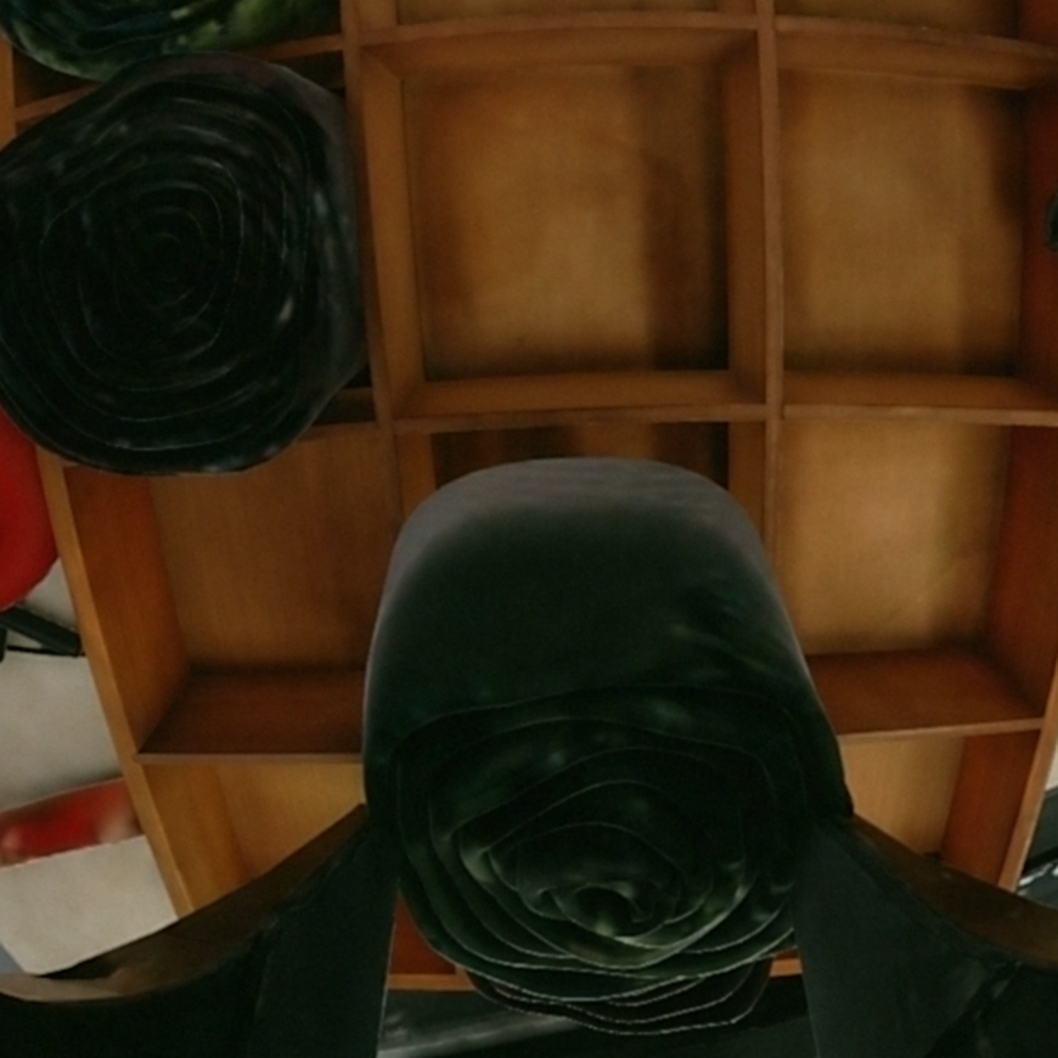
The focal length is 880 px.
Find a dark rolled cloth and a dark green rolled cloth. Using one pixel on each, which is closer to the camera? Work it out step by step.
Dark rolled cloth: at (208, 253), depth ≈ 15.4 cm
Dark green rolled cloth: at (503, 783), depth ≈ 11.9 cm
Comparison: 11.9 < 15.4
Answer: dark green rolled cloth
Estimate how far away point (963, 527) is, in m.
0.241
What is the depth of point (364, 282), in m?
0.172
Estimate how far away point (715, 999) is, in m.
0.225
